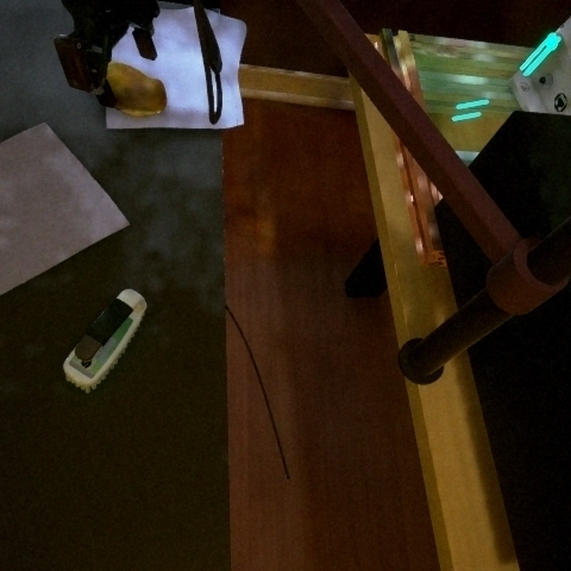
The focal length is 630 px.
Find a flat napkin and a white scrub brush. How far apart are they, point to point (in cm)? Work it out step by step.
Flat napkin: pixel (5, 219), depth ≈ 69.2 cm
White scrub brush: pixel (119, 331), depth ≈ 63.9 cm
Difference across the image ≈ 18.3 cm
Depth difference = 69.2 − 63.9 = 5.3 cm
Distance = √(difference across the image² + depth difference²) = √(18.3² + 5.3²) = 19.1 cm
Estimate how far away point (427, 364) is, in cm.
65.7
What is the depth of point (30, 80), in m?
0.784
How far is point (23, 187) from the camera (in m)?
0.713
